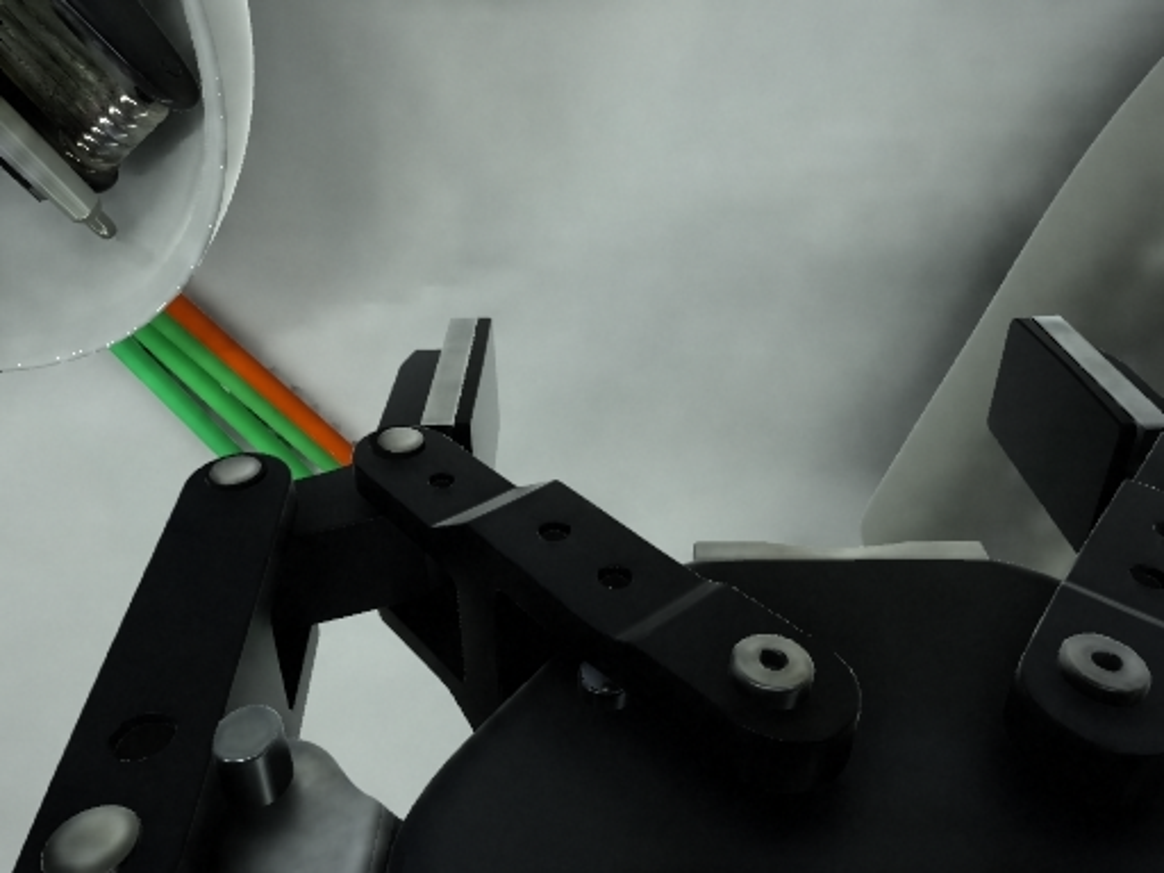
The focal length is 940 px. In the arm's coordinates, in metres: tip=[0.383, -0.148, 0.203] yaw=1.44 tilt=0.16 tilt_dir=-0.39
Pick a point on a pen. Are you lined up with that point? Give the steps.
Pen: pixel (14, 137)
Going straight down, the gripper lands at: (696, 107)
Gap right in the image: about -0.155 m
Gap up in the image: about 0.013 m (measured parallel to the ground, though from here the point appears below the landing spot)
Image right, in the arm's axes = (cos(yaw), sin(yaw)) = (cos(1.44), sin(1.44)) = (0.130, 0.991)
Image up, in the arm's axes = (-sin(yaw), cos(yaw)) = (-0.991, 0.130)
Move = gap right * image right + gap up * image up = -0.155 * (0.130, 0.991) + 0.013 * (-0.991, 0.130) = (-0.033, -0.152) m
Target = tip + move = (0.383, -0.148) + (-0.033, -0.152) = (0.350, -0.300) m
Length of the move = sqrt((-0.033)^2 + (-0.152)^2) = 0.156 m
Lined up (within 0.02 m)? 0.156 >= 0.02, so no
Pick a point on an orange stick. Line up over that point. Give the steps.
Orange stick: pixel (321, 428)
Going straight down, the gripper lands at: (696, 107)
Gap right in the image: about -0.122 m
Gap up in the image: about -0.113 m
Image right, in the arm's axes = (cos(yaw), sin(yaw)) = (cos(1.44), sin(1.44)) = (0.130, 0.991)
Image up, in the arm's axes = (-sin(yaw), cos(yaw)) = (-0.991, 0.130)
Move = gap right * image right + gap up * image up = -0.122 * (0.130, 0.991) + (-0.113) * (-0.991, 0.130) = (0.096, -0.136) m
Target = tip + move = (0.383, -0.148) + (0.096, -0.136) = (0.479, -0.284) m
Length of the move = sqrt(0.096^2 + (-0.136)^2) = 0.166 m
Lined up before moving (within 0.02 m)? 0.166 >= 0.02, so no
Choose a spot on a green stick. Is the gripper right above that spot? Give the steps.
Green stick: pixel (223, 439)
Going straight down, the gripper lands at: (696, 107)
Gap right in the image: about -0.159 m
Gap up in the image: about -0.120 m
Image right, in the arm's axes = (cos(yaw), sin(yaw)) = (cos(1.44), sin(1.44)) = (0.130, 0.991)
Image up, in the arm's axes = (-sin(yaw), cos(yaw)) = (-0.991, 0.130)
Move = gap right * image right + gap up * image up = -0.159 * (0.130, 0.991) + (-0.120) * (-0.991, 0.130) = (0.098, -0.173) m
Target = tip + move = (0.383, -0.148) + (0.098, -0.173) = (0.481, -0.321) m
Length of the move = sqrt(0.098^2 + (-0.173)^2) = 0.199 m
Lined up (within 0.02 m)? 0.199 >= 0.02, so no
